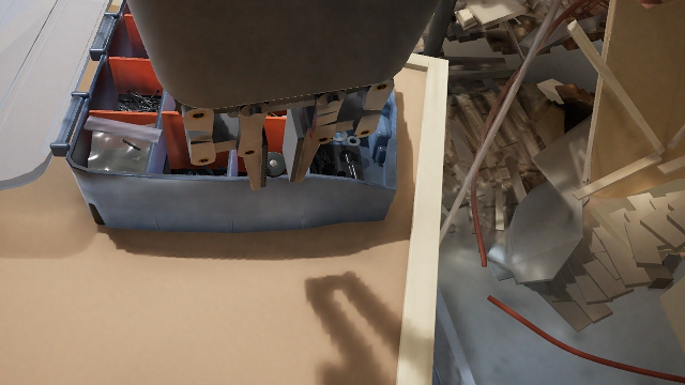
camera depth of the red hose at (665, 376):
47.5 in
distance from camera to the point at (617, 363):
48.7 in
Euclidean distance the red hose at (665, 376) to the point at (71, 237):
51.2 in
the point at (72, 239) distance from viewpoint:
13.8 in
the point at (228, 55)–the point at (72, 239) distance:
10.2 in
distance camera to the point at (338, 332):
12.9 in
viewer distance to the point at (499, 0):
40.3 in
